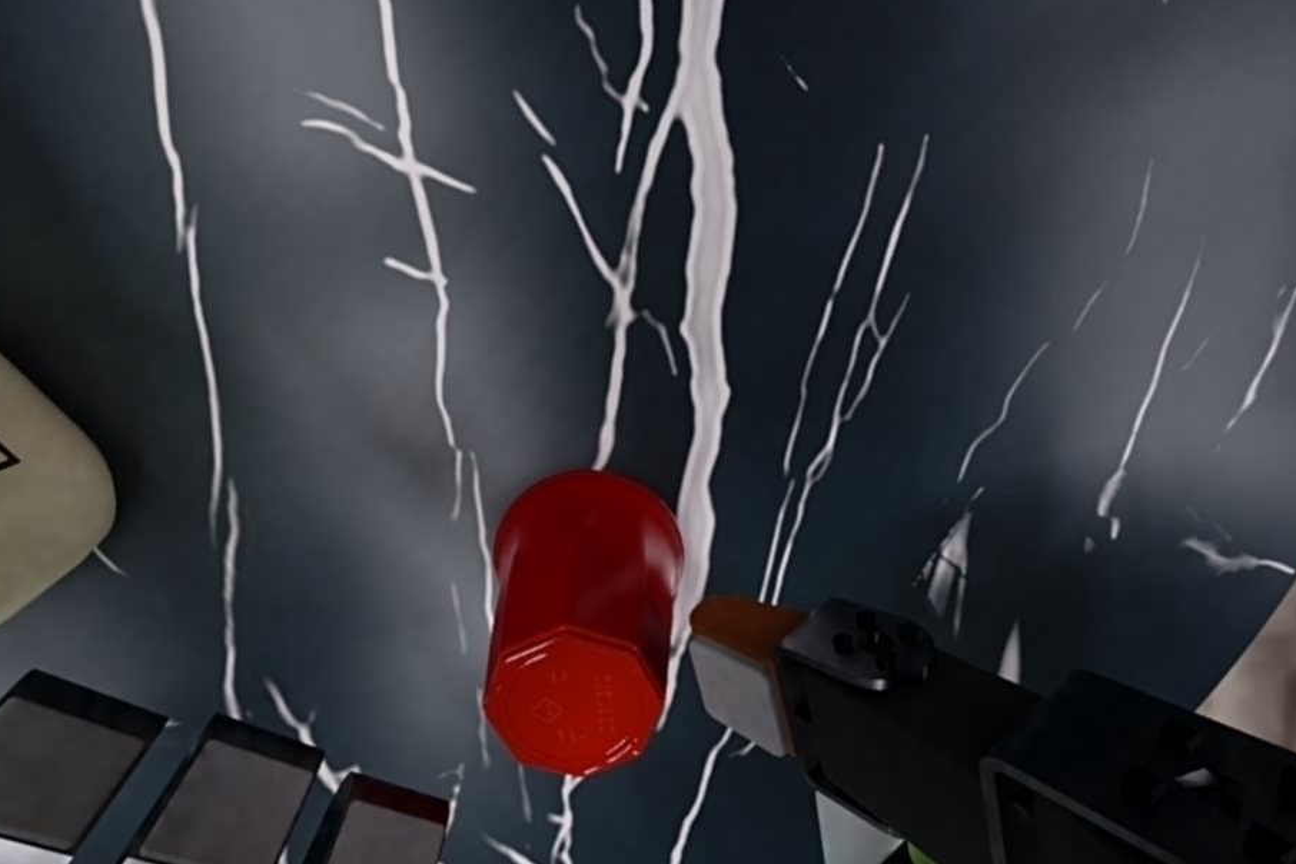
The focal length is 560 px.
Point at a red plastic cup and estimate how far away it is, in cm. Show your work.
Position in the image: (557, 567)
Edge pixels: (559, 772), (600, 470)
Apparent size = √((600 - 559)² + (772 - 470)²) = 305 px
Actual size ≈ 9.5 cm
Distance from the camera = focal length · actual size / apparent size = 560 · 9.5 / 305 = 17.4 cm
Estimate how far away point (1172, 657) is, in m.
0.24
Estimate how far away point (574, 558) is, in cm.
16.5
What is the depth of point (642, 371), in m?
0.20
